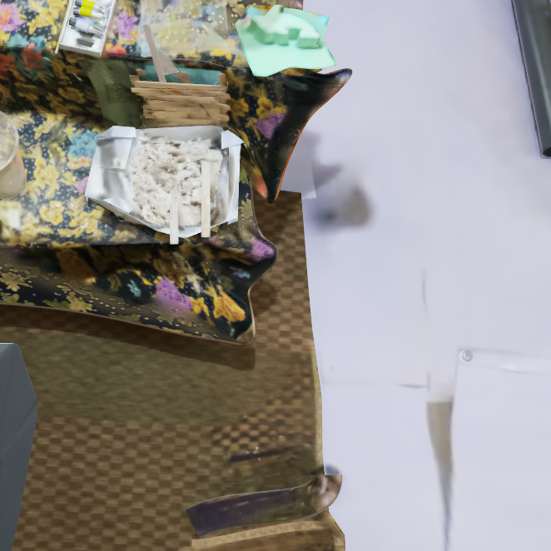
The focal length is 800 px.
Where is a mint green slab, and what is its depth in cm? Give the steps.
Location: (260, 32)
Edge pixels: (240, 43), (325, 31)
Apparent size = sqrt((325 - 240)^2 + (43 - 31)^2) = 86 px
Actual size: about 10.2 cm
Distance from the camera = focal length * actual size / apparent size = 800 * 10.2 / 86 = 94.9 cm
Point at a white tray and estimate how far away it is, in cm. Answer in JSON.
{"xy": [116, 188], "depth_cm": 98.9}
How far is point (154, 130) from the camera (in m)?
0.996
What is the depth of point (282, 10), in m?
0.929
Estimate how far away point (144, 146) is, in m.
1.002
